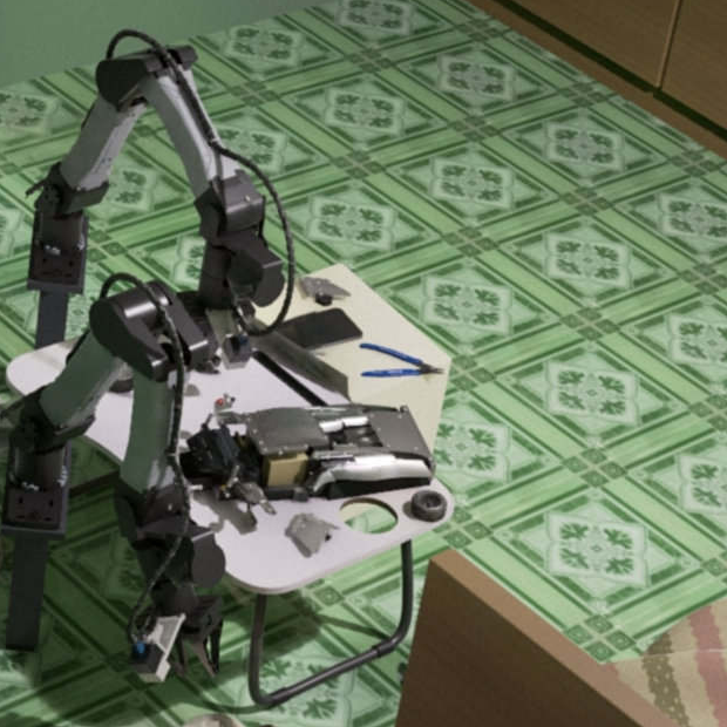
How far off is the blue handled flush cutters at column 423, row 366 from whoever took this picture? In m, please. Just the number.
3.97
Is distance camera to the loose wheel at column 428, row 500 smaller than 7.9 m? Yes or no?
Yes
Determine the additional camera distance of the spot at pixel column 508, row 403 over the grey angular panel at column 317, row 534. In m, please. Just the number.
0.82
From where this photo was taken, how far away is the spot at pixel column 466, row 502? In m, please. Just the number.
4.11
